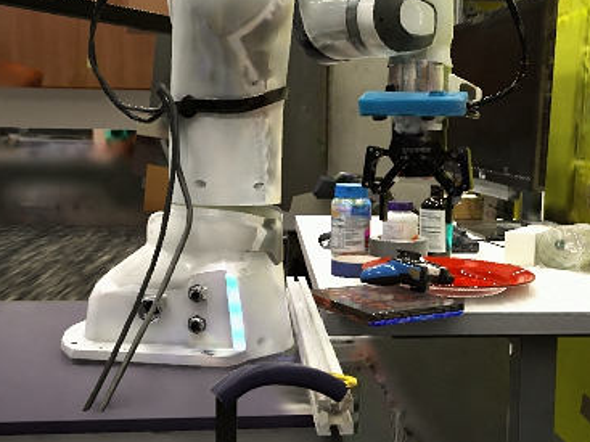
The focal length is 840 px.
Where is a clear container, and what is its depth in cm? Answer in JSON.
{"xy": [569, 254], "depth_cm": 142.1}
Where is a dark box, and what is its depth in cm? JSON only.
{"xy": [402, 301], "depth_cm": 107.2}
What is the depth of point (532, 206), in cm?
194.5
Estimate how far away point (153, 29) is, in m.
1.260
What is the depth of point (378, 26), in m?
1.031
